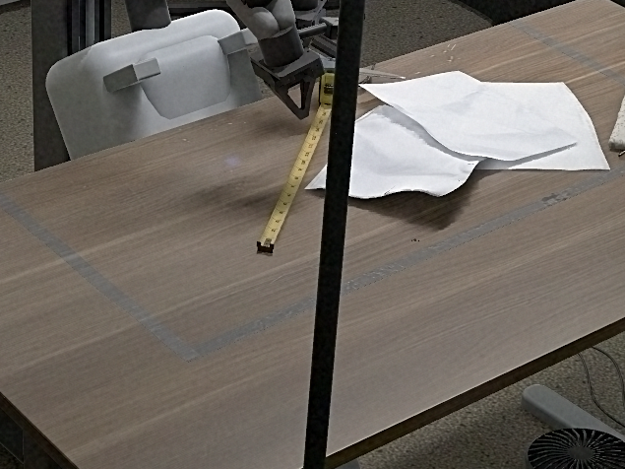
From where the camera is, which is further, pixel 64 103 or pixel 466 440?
pixel 466 440

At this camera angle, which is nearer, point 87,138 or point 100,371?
point 100,371

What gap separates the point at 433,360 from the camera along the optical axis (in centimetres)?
217.0

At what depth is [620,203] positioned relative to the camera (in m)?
2.525

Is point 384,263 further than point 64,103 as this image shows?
No

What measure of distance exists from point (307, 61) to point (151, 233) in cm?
31.5

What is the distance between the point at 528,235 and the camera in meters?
2.433

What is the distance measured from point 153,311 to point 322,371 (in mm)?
506

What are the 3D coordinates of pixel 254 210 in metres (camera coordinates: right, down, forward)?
(-0.081, -0.033, 2.444)

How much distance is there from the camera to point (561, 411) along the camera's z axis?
3463mm

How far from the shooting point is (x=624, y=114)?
8.932 ft

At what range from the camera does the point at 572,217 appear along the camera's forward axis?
2.484 m

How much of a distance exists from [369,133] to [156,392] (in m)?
0.702

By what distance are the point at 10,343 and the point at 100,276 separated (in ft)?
0.605

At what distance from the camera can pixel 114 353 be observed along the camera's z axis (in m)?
2.138

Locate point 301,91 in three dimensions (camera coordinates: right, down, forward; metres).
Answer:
(-0.015, -0.201, 2.471)

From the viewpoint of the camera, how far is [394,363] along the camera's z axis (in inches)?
85.01
